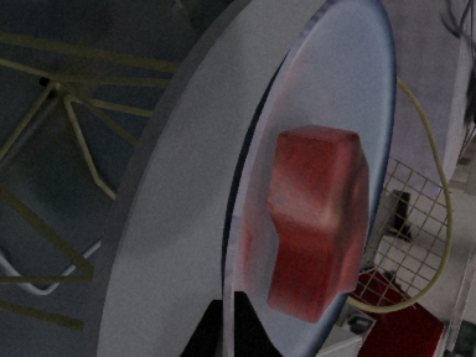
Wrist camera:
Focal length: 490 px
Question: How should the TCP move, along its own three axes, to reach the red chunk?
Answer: right by 1.1 inches; up by 0.7 inches; forward by 1.0 inches

